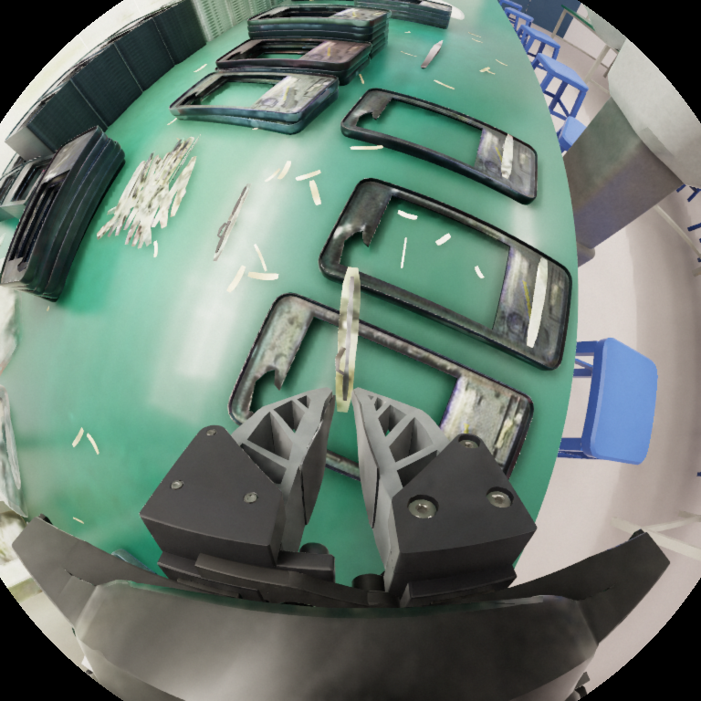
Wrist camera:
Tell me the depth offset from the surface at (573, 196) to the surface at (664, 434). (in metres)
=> 0.604 m
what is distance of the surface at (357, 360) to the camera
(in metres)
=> 0.160 m
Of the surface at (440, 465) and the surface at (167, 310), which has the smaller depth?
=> The surface at (440, 465)
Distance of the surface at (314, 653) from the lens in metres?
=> 0.010 m
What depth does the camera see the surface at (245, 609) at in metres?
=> 0.013 m
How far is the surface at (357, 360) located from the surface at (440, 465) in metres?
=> 0.109 m
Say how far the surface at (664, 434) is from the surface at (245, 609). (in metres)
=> 1.986 m
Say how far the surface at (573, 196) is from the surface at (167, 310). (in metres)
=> 0.445 m
